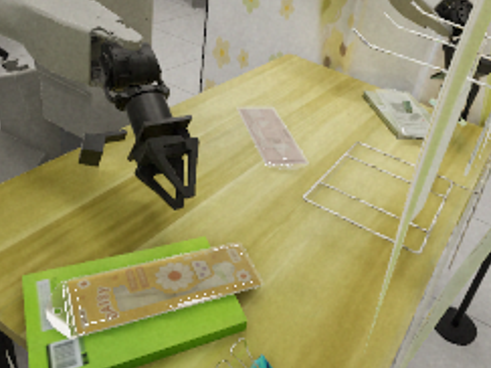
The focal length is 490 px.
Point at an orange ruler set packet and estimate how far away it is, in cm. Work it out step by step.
Pixel: (144, 298)
Edge pixels: (46, 316), (250, 258)
Apparent span = sqrt((250 - 46)^2 + (316 - 258)^2) = 212 px
Actual span: about 24.0 cm
Distance = focal length * actual span / apparent span = 490 * 24.0 / 212 = 55.5 cm
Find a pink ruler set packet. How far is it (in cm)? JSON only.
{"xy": [283, 154], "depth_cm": 92.4}
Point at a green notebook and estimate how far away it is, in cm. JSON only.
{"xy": [168, 338], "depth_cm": 53.9}
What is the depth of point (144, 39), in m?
1.06
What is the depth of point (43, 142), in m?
1.22
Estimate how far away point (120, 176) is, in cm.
78.8
